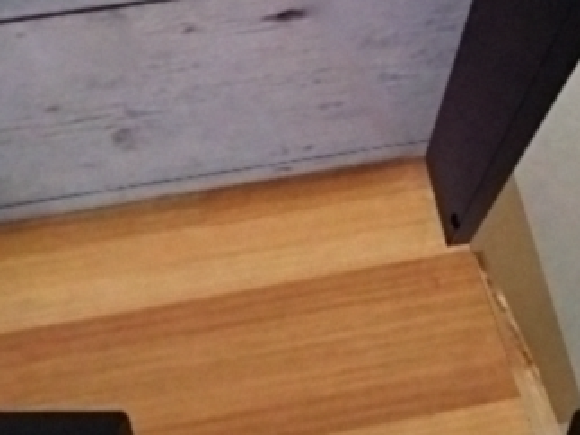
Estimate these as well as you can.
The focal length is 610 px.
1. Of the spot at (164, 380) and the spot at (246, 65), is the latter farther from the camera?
Nope.
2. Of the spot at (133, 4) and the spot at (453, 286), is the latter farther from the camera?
Yep.
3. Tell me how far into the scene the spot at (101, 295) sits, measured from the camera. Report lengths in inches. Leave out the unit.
10.2
